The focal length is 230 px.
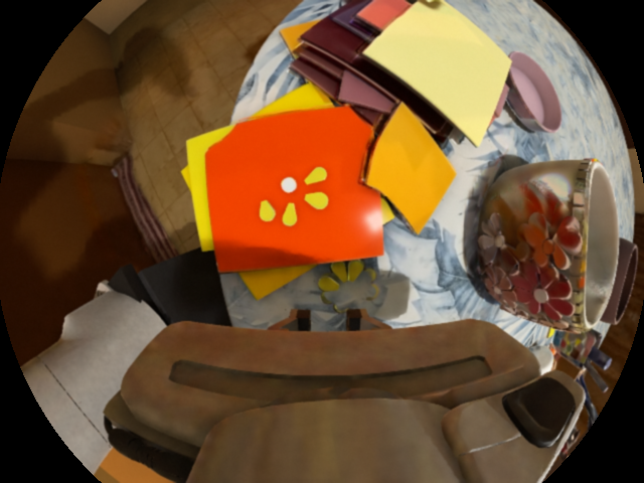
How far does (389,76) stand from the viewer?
0.148m

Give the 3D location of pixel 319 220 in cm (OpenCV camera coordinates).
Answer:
(-0.2, -1.6, 17.9)

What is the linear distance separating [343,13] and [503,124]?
0.210 metres

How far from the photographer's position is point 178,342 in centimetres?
9.2

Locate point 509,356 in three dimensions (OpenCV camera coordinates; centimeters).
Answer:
(8.6, 5.2, 6.8)

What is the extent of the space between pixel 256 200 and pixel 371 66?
0.495 feet

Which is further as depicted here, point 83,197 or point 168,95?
point 168,95

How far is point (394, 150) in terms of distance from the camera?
162 mm

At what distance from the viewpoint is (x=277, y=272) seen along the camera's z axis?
0.195 metres

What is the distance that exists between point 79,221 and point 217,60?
3.106 feet

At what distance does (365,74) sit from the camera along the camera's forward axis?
0.493ft

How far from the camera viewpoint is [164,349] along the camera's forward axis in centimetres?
8.4

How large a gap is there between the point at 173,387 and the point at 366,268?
0.173 metres

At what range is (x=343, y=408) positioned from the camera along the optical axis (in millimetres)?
38

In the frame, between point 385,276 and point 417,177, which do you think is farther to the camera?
point 385,276

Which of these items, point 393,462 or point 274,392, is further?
point 274,392

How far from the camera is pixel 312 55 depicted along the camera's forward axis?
15.1 cm
